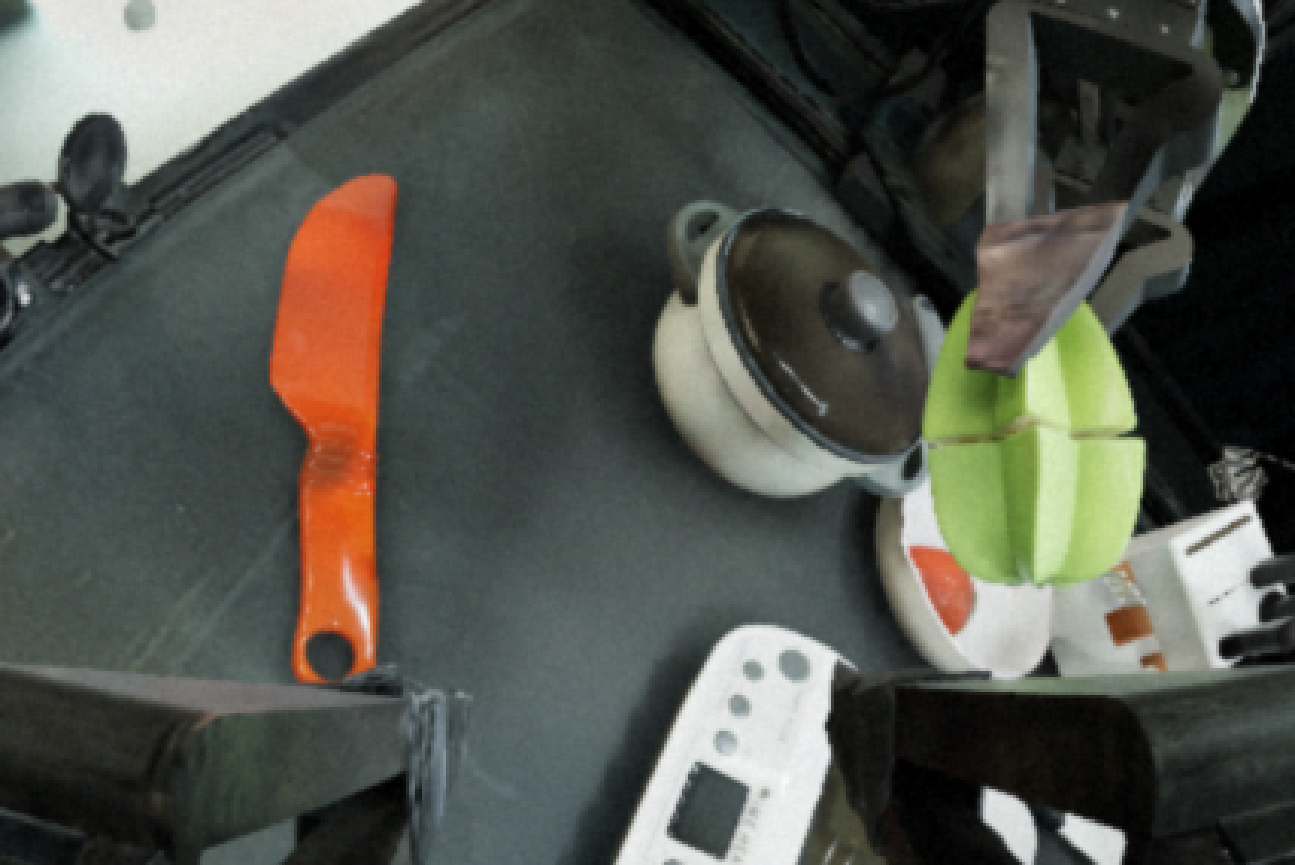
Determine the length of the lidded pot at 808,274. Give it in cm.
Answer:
~11.3 cm
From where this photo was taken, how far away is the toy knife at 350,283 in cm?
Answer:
~29.3 cm
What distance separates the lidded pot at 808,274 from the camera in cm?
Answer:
~33.4 cm
